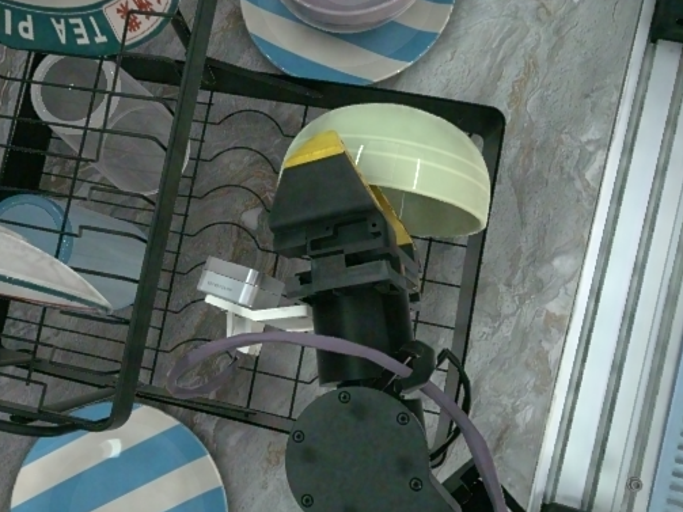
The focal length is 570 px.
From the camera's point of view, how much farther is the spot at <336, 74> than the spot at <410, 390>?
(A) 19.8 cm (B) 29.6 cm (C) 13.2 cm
B
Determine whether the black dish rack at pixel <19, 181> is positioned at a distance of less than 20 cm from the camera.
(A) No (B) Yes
A
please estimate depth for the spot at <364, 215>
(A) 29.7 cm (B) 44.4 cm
A
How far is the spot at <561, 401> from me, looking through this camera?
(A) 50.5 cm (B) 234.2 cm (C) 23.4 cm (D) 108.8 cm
A
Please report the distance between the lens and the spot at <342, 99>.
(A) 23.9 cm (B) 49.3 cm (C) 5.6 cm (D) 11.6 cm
B
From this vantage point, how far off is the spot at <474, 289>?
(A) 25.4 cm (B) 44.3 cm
B
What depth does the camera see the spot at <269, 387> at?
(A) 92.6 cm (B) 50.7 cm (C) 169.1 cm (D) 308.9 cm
B
